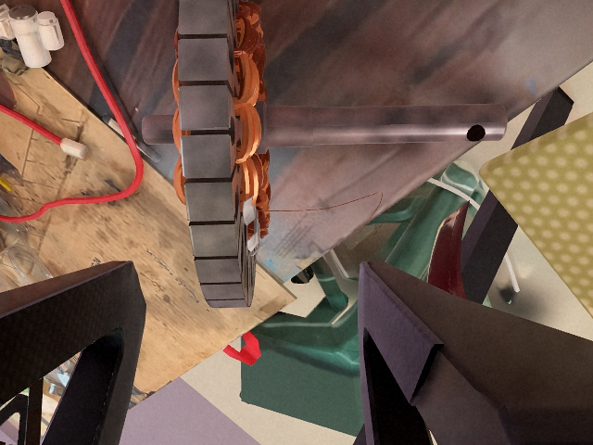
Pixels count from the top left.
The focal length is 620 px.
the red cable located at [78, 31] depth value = 32.1 cm.
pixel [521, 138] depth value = 95.5 cm.
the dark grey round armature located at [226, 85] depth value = 15.9 cm.
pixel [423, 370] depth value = 6.1 cm.
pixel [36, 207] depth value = 48.8 cm.
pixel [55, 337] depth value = 8.0 cm.
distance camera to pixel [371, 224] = 125.3 cm.
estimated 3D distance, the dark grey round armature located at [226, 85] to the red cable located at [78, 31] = 19.7 cm.
